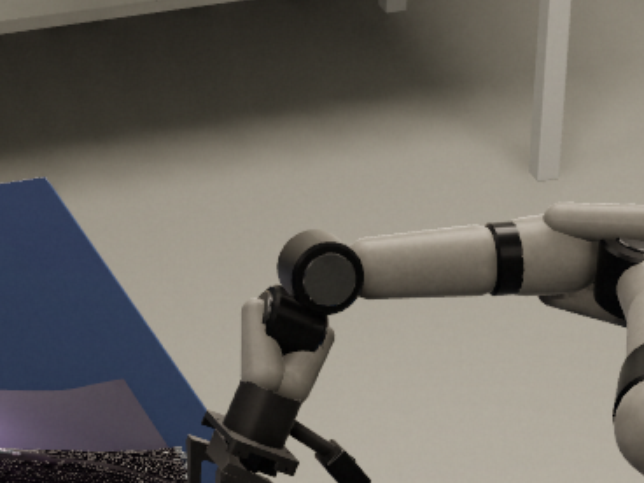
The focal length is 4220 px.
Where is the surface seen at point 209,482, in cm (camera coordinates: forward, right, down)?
(413.0, -11.1, 23.6)

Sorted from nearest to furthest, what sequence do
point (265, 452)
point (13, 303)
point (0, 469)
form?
point (265, 452) < point (0, 469) < point (13, 303)

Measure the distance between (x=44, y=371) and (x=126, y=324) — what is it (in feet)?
0.422

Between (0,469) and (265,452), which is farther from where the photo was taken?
(0,469)

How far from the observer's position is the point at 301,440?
142.69 inches

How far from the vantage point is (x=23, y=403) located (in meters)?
4.239

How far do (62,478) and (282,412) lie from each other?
48.1 centimetres

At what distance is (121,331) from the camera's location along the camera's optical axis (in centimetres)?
437.8

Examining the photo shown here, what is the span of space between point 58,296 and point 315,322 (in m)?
0.868

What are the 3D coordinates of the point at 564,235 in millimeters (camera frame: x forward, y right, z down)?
(3628, 208, -5)

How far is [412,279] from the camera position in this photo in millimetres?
3600

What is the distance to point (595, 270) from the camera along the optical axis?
3641mm

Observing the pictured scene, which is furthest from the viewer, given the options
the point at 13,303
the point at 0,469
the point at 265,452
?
the point at 13,303

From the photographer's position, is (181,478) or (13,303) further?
(13,303)

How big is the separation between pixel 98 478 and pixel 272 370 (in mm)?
480

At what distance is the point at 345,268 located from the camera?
357.8 cm

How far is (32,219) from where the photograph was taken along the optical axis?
458.3 cm

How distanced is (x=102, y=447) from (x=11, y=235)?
45.2 cm

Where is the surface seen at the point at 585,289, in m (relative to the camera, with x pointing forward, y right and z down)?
(3.655, 0.228, 0.042)

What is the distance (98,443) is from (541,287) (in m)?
0.696

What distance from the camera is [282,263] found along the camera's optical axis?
3605mm

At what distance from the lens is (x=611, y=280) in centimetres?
361.6

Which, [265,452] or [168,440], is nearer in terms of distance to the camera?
[265,452]
